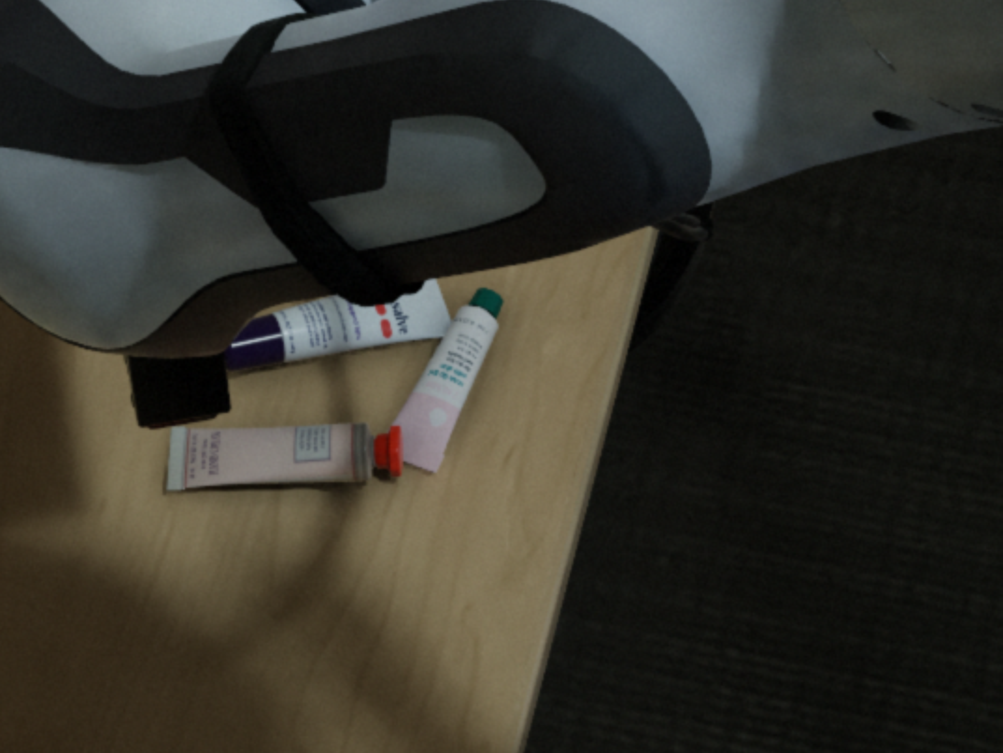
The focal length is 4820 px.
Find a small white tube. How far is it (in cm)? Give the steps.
Position in the image: (451, 359)
Edges: (426, 366), (472, 386)
Size in the image = sqrt((472 - 426)^2 + (386 - 366)^2) = 50 px
True size ≈ 1.8 cm
Distance from the camera = focal length * true size / size in the image = 4820 * 1.8 / 50 = 173.5 cm
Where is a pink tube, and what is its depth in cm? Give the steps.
Position in the image: (217, 445)
Edges: (168, 458), (373, 454)
Size in the image = sqrt((373 - 168)^2 + (458 - 454)^2) = 205 px
True size ≈ 7.2 cm
Distance from the camera = focal length * true size / size in the image = 4820 * 7.2 / 205 = 169.3 cm
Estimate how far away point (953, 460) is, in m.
2.58
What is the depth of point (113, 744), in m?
1.60
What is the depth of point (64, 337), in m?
1.17
